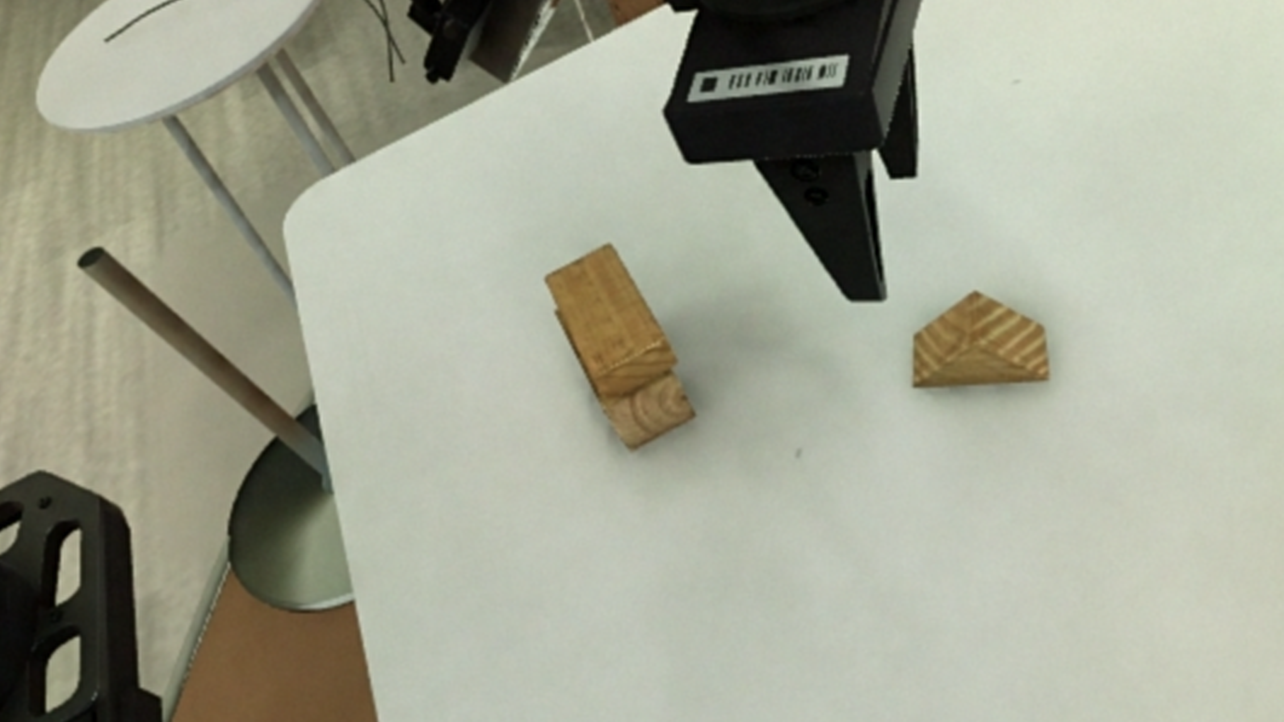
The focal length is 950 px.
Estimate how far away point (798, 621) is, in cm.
30.5
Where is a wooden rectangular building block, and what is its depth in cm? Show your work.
Location: (616, 328)
Endpoints: (574, 339), (646, 302)
Size in pixels = √((646 − 574)² + (339 − 302)²) = 81 px
Physical size ≈ 2.9 cm
Depth = focal length × physical size ÷ size in pixels = 950 × 2.9 ÷ 81 = 34.0 cm
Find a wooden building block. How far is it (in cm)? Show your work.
Location: (989, 350)
Endpoints: (913, 341), (1046, 334)
Size in pixels = √((1046 − 913)² + (341 − 334)²) = 133 px
Physical size ≈ 4.7 cm
Depth = focal length × physical size ÷ size in pixels = 950 × 4.7 ÷ 133 = 33.6 cm
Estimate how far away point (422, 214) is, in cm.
48.4
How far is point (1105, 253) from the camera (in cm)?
35.8
